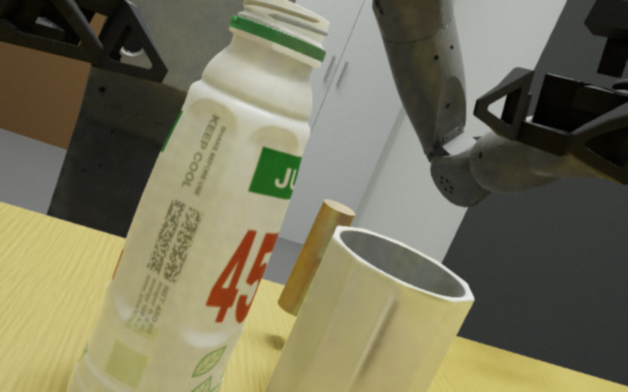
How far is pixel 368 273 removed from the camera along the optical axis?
26.9 cm

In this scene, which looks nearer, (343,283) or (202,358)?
(202,358)

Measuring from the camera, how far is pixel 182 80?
623 mm

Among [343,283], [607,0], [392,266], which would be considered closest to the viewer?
[343,283]

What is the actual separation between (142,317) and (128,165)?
0.509 m

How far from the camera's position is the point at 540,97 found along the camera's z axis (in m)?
0.536

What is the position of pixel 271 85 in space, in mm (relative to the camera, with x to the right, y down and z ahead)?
(-16, -42, 209)

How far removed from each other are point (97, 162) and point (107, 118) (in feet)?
0.197

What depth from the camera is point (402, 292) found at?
10.35 inches

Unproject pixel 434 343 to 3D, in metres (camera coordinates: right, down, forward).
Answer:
(0.060, 0.073, 0.276)

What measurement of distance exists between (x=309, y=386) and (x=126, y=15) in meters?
0.381

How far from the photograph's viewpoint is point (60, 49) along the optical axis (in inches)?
16.08

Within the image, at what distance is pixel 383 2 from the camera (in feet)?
2.575

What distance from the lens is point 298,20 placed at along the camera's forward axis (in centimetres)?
20.9

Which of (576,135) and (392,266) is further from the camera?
(576,135)

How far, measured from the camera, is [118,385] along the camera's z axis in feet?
0.740

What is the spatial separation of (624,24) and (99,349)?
1.508 feet
